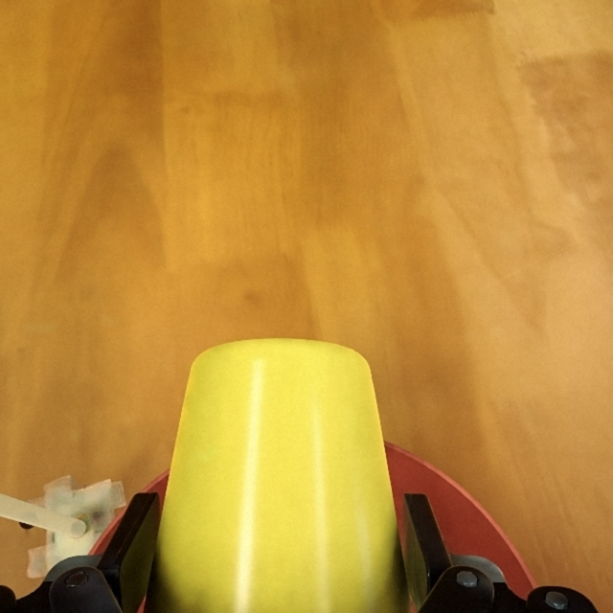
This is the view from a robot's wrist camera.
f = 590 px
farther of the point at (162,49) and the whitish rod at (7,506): The point at (162,49).
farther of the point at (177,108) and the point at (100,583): The point at (177,108).
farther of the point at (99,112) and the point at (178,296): The point at (99,112).
